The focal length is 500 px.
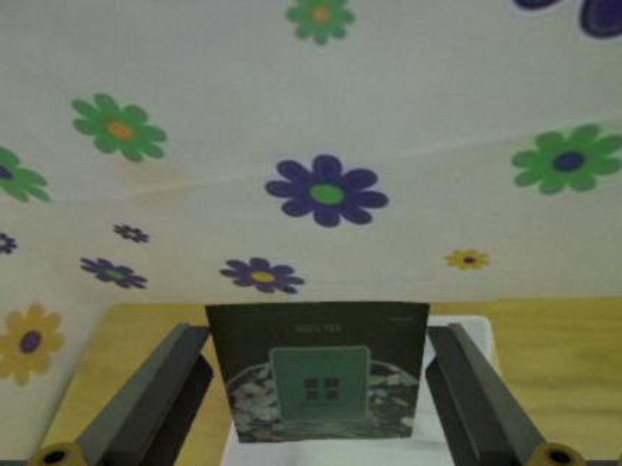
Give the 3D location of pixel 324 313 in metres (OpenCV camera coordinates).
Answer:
(0.005, 0.029, 0.178)

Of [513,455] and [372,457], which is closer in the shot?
[513,455]

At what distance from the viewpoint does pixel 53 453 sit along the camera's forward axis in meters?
0.108

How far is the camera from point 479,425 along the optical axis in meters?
0.122

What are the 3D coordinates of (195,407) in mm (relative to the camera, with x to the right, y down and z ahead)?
(-37, 56, 163)

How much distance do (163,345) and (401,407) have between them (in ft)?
0.338

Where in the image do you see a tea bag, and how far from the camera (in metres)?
(340,358), 0.189 metres

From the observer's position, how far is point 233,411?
214 mm

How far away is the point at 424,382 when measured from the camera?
0.366 m

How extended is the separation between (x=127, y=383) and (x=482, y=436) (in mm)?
96

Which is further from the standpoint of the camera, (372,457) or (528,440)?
(372,457)

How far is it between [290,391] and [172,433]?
64mm

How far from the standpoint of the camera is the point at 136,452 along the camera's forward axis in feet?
0.383

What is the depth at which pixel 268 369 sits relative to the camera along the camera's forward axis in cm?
19.4

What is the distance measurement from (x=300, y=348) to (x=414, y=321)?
43 millimetres

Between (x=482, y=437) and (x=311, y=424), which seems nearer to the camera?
(x=482, y=437)

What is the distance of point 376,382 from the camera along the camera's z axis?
7.79 inches

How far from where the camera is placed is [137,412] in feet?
0.430
